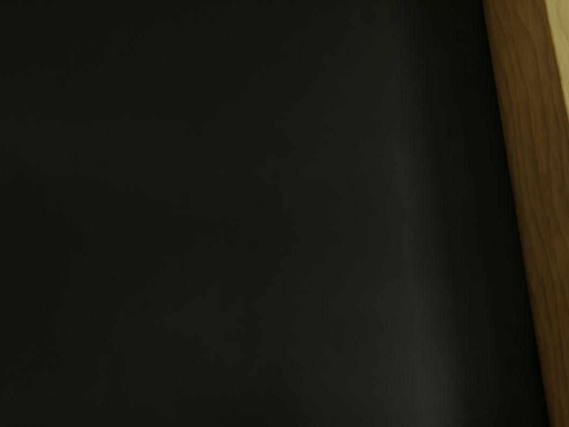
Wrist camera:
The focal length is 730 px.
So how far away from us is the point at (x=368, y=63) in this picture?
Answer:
I'd say 8.7 inches.
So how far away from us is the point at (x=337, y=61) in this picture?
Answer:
I'd say 8.7 inches.
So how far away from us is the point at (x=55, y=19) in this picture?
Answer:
I'd say 9.1 inches.
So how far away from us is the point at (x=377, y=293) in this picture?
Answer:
I'd say 7.6 inches.
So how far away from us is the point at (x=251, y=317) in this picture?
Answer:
I'd say 7.5 inches.
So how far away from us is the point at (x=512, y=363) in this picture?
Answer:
I'd say 7.3 inches.
